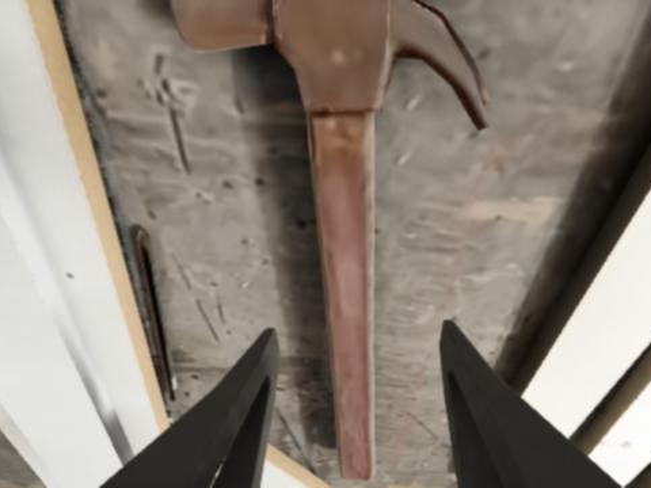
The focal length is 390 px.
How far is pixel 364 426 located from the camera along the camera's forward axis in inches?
11.58

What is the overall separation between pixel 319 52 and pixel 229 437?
4.93 inches

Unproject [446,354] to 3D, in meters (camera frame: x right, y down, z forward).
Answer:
(0.040, 0.036, 0.122)

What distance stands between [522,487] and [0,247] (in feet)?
0.789

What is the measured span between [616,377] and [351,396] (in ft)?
0.612

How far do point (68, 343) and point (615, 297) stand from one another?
1.065 ft

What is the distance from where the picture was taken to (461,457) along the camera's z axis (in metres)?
0.109

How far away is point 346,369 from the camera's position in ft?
0.833

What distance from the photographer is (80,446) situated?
326 millimetres

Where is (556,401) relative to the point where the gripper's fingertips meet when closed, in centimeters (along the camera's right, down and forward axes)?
(16.2, 8.7, 14.1)

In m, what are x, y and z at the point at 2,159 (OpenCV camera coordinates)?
(-0.142, -0.038, 0.192)

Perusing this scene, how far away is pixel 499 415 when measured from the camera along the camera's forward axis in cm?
8.3

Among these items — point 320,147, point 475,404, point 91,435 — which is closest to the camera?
point 475,404

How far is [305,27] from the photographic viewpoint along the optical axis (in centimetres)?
13.7

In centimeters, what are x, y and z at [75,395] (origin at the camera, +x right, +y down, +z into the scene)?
(-16.5, 10.1, 28.3)

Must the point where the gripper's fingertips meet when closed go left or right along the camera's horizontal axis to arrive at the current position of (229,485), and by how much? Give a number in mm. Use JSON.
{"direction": "left", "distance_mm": 39}

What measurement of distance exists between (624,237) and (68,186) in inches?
10.89

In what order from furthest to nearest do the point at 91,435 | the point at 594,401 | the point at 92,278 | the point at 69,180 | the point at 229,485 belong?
the point at 91,435, the point at 594,401, the point at 92,278, the point at 69,180, the point at 229,485

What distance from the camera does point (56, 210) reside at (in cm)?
21.1

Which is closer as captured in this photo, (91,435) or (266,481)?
(91,435)

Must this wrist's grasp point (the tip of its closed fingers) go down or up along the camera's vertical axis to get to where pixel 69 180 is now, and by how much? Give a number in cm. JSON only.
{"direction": "up", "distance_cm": 6.2}

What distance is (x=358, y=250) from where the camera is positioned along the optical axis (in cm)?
19.4

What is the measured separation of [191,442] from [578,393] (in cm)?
28.9

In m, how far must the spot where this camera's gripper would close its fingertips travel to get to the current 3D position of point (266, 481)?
0.328

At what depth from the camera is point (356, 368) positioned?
0.828 feet

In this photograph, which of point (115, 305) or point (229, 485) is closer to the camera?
point (229, 485)

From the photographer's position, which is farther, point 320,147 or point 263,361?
point 320,147
